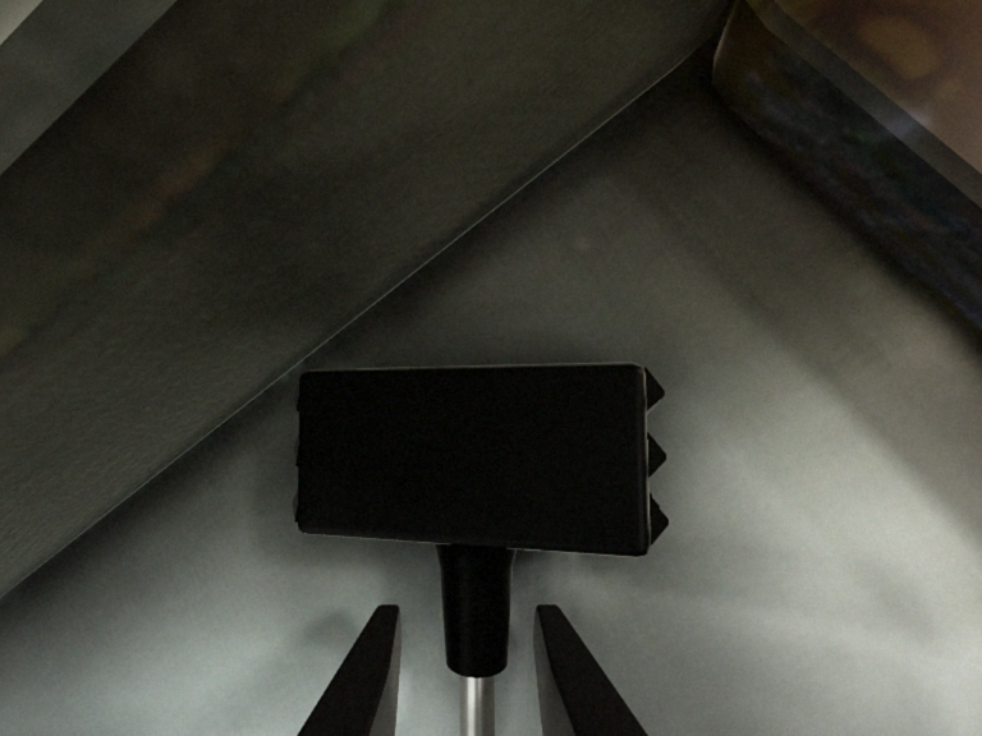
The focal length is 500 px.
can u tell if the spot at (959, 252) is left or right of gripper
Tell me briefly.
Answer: Confirmed: right.
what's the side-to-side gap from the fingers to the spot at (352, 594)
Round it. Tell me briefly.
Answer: 3 centimetres left, more or less.
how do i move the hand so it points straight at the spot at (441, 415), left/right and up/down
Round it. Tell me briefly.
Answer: Move the gripper 0 centimetres left and 4 centimetres up.
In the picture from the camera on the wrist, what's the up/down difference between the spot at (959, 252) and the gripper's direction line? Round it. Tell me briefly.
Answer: Jog 7 centimetres up.
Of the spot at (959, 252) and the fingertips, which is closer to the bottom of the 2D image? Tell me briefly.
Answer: The fingertips are nearer the bottom of the 2D image than the spot at (959, 252).
